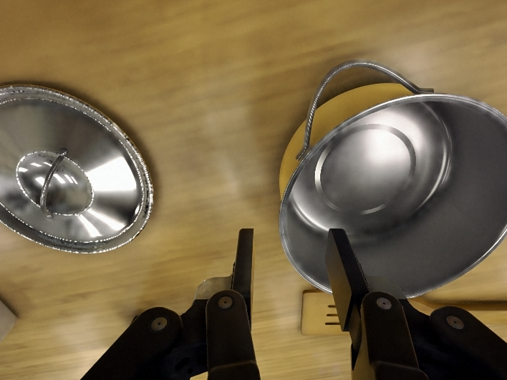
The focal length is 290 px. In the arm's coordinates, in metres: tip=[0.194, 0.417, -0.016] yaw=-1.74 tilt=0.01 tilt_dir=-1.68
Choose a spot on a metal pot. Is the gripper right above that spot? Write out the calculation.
Metal pot: pixel (423, 167)
Spot straight below the gripper: (281, 182)
Error right in the image: about 0.094 m
Error up in the image: about 0.008 m
Image right, in the arm's axes = (cos(yaw), sin(yaw)) = (cos(-1.74), sin(-1.74)) = (-0.168, -0.986)
Image up, in the arm's axes = (-sin(yaw), cos(yaw)) = (0.986, -0.168)
Move = error right * image right + error up * image up = 0.094 * (-0.168, -0.986) + 0.008 * (0.986, -0.168) = (-0.008, -0.094) m
New position = tip + move = (0.194, 0.417) + (-0.008, -0.094) = (0.186, 0.323) m
Length of the move = sqrt((-0.008)^2 + (-0.094)^2) = 0.094 m
Lined up (within 0.02 m)? 0.094 >= 0.02, so no
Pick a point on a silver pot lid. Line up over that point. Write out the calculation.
Silver pot lid: pixel (85, 203)
Spot straight below the gripper: (281, 182)
Error right in the image: about -0.131 m
Error up in the image: about -0.013 m
Image right, in the arm's axes = (cos(yaw), sin(yaw)) = (cos(-1.74), sin(-1.74)) = (-0.168, -0.986)
Image up, in the arm's axes = (-sin(yaw), cos(yaw)) = (0.986, -0.168)
Move = error right * image right + error up * image up = -0.131 * (-0.168, -0.986) + (-0.013) * (0.986, -0.168) = (0.009, 0.131) m
New position = tip + move = (0.194, 0.417) + (0.009, 0.131) = (0.203, 0.548) m
Length of the move = sqrt(0.009^2 + 0.131^2) = 0.131 m
Lined up before moving (within 0.02 m)? 0.131 >= 0.02, so no
